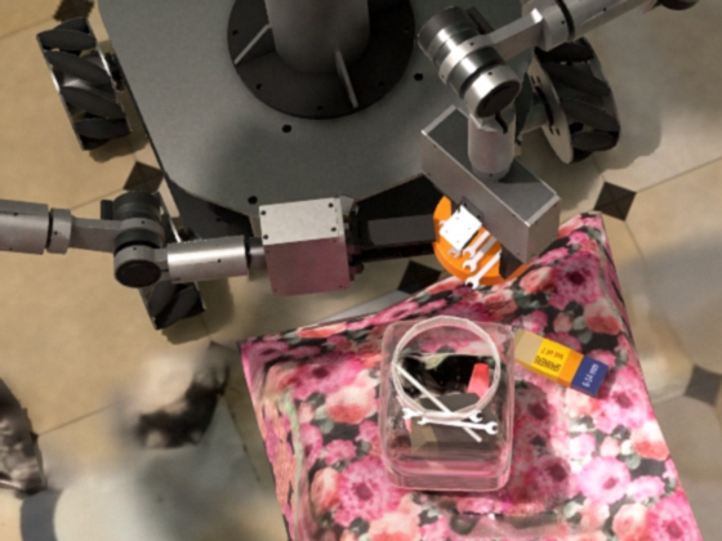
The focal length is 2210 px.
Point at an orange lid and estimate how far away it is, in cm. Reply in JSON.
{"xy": [445, 210], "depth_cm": 228.5}
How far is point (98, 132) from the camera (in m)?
3.12
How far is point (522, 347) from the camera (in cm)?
244.3
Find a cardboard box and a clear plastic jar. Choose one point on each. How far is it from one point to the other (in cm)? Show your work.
Cardboard box: at (549, 358), depth ≈ 243.8 cm
Clear plastic jar: at (405, 437), depth ≈ 223.1 cm
Gap across the image ≈ 17.5 cm
Depth gap = 243.8 - 223.1 = 20.7 cm
Straight-line distance = √(gap across the image² + depth gap²) = √(17.5² + 20.7²) = 27.1 cm
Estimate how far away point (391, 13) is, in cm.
293.7
